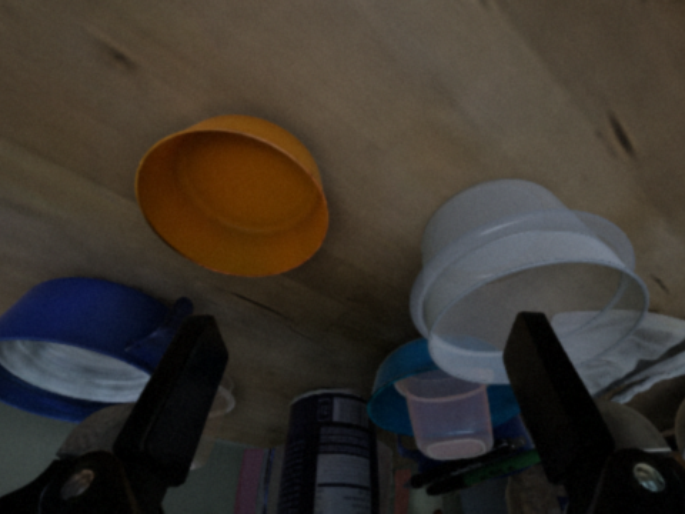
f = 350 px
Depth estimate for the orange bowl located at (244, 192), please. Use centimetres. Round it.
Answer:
The camera is 18 cm from the orange bowl located at (244, 192).
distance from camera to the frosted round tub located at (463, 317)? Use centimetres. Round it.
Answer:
I'd say 19 cm.
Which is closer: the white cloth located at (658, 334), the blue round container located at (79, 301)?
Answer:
Closer: the blue round container
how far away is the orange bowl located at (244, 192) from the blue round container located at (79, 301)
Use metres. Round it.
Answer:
Approximately 0.11 m.
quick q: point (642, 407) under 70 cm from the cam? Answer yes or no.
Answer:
Yes.
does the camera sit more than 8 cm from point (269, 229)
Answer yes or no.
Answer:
Yes.
